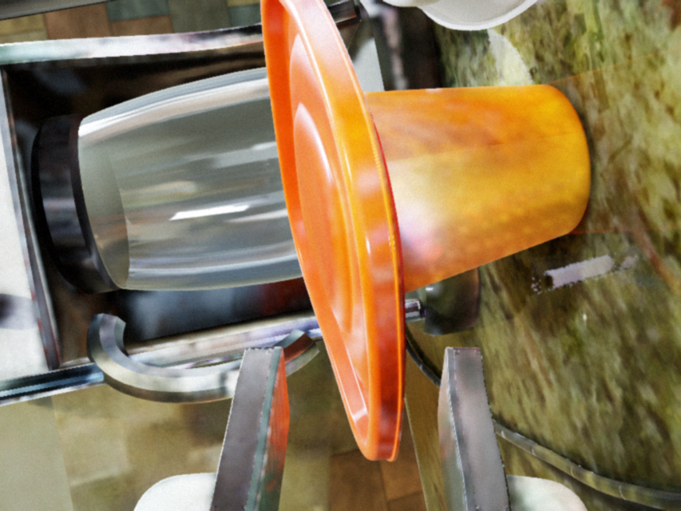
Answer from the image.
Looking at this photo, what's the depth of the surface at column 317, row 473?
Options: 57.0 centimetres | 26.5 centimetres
57.0 centimetres
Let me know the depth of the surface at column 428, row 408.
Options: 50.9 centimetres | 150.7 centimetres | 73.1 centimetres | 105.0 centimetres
50.9 centimetres
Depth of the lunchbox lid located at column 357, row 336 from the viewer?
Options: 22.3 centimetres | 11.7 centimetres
22.3 centimetres
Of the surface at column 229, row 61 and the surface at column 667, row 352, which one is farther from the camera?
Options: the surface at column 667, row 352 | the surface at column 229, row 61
the surface at column 229, row 61
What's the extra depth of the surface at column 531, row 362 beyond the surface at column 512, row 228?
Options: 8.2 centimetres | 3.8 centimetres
8.2 centimetres
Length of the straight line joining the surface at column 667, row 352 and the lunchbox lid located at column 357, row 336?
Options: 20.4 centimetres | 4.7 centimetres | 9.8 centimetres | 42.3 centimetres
9.8 centimetres
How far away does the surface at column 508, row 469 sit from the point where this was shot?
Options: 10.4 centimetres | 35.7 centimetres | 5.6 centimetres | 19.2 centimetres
35.7 centimetres
